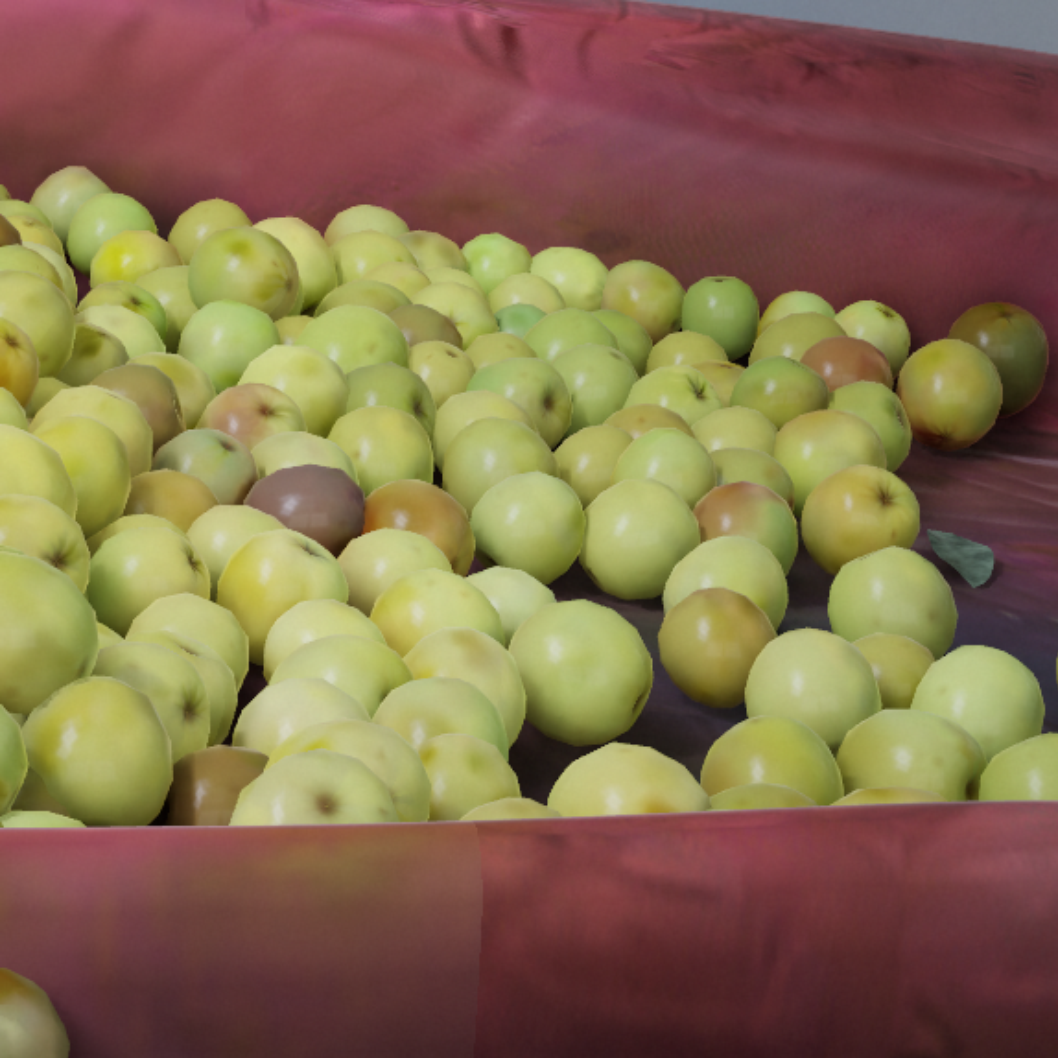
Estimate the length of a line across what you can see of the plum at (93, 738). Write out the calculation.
Real span: about 3.3 cm
Edges: (57, 690), (153, 818)
Apparent span = sqrt((153 - 57)^2 + (818 - 690)^2) = 160 px
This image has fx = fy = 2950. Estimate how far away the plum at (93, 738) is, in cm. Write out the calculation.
Depth = focal length * real span / apparent span = 2950 * 3.3 / 160 = 60.8 cm
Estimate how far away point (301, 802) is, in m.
0.577
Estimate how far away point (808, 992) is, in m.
0.528
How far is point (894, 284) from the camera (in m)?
1.103
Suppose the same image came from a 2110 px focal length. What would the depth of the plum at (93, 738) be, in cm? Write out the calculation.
Depth = focal length * real span / apparent span = 2110 * 3.3 / 160 = 43.5 cm
